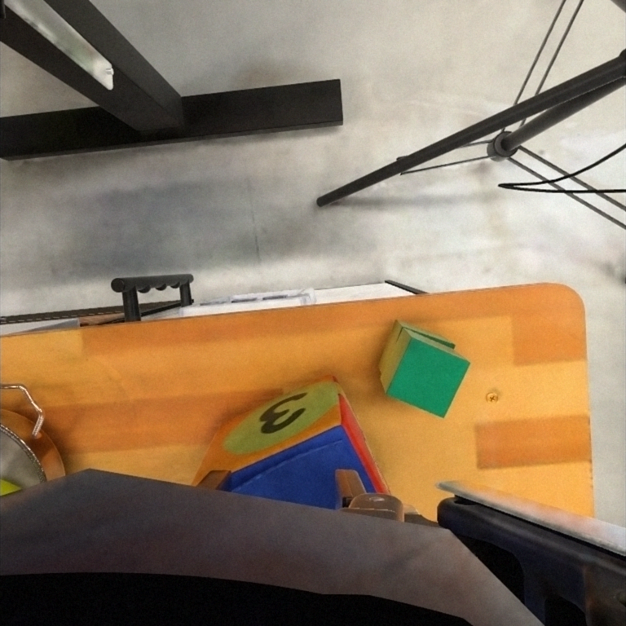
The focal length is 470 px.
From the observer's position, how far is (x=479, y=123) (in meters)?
0.539

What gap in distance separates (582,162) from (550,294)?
674mm

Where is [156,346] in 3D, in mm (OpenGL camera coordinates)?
(-94, -20, -278)

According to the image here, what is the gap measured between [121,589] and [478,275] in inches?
33.86

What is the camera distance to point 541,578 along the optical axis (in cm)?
7.7

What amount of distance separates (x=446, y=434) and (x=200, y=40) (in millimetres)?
809

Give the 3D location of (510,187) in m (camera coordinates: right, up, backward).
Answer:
(0.206, 0.130, -0.485)

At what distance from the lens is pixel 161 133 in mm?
793

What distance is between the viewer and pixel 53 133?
2.638 ft

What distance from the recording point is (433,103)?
79.9 centimetres

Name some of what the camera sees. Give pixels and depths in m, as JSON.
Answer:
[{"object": "green block", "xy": [412, 362], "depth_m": 0.212}, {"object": "light stand", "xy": [565, 104], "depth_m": 0.516}]

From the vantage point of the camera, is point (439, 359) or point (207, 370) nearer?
point (439, 359)

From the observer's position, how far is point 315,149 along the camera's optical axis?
818 mm

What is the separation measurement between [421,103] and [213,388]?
70.5 cm

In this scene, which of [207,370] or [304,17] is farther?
[304,17]

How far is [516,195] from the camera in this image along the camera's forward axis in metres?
0.809

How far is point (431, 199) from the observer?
2.681 ft

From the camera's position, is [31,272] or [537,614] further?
[31,272]
